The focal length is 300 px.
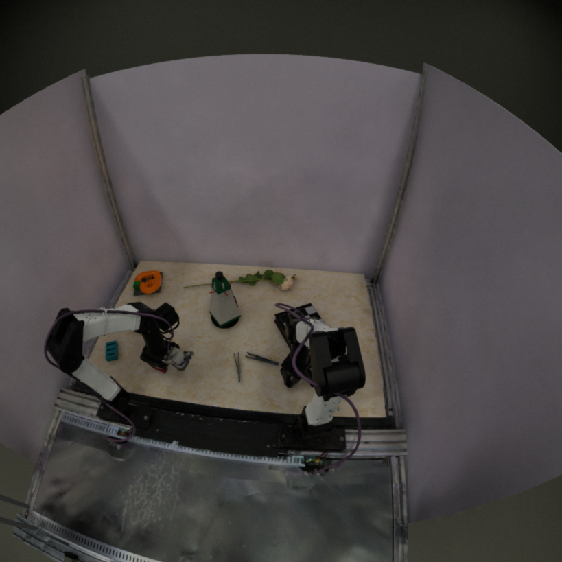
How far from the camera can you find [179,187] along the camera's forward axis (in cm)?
116.2

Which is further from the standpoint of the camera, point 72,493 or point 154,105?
point 154,105

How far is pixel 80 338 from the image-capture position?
568mm

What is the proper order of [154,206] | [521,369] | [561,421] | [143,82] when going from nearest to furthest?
[561,421], [521,369], [143,82], [154,206]

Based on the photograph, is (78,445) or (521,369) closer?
(521,369)

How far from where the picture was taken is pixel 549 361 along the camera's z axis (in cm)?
33.4

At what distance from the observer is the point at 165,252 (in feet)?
4.570

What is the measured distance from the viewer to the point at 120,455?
2.570 feet

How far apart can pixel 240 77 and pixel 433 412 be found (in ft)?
3.869

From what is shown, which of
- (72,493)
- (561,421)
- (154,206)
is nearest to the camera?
(561,421)

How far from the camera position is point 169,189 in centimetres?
116.6

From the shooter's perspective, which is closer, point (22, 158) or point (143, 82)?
point (22, 158)

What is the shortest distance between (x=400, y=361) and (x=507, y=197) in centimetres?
69.7

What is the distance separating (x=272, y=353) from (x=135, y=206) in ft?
2.858

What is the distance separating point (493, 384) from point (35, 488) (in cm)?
131.2

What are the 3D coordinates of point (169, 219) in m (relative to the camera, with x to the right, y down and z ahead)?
(-0.487, -0.278, 1.267)

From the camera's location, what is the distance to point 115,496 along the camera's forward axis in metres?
0.644

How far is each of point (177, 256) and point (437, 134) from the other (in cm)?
120.5

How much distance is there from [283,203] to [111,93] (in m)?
0.822

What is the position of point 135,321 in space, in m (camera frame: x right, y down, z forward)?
(-0.376, 0.100, 0.721)

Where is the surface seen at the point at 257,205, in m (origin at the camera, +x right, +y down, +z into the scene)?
(-0.093, -0.306, 1.208)

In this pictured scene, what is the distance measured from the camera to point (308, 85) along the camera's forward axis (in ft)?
2.875

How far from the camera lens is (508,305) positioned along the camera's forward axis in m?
0.461
